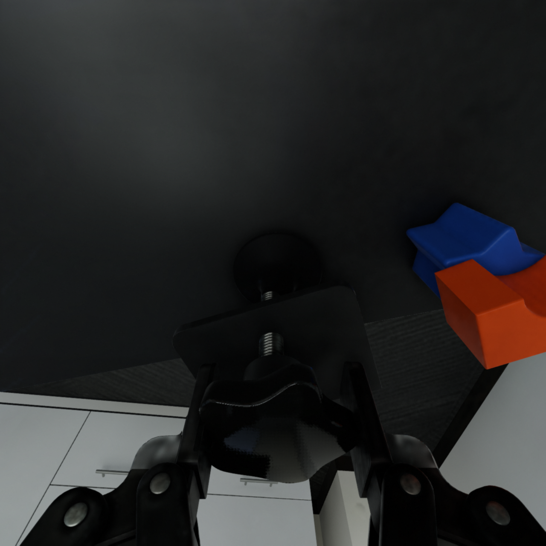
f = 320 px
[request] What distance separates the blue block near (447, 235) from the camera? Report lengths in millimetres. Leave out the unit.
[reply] 145
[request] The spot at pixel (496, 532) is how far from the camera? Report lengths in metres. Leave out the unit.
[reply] 0.07
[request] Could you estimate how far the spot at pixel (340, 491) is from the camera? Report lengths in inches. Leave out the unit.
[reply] 58
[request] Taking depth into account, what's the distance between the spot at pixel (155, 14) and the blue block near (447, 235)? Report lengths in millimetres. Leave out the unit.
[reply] 149
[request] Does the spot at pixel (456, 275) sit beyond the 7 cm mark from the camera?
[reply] Yes.
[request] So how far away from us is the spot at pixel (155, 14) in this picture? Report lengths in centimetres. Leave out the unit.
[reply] 12
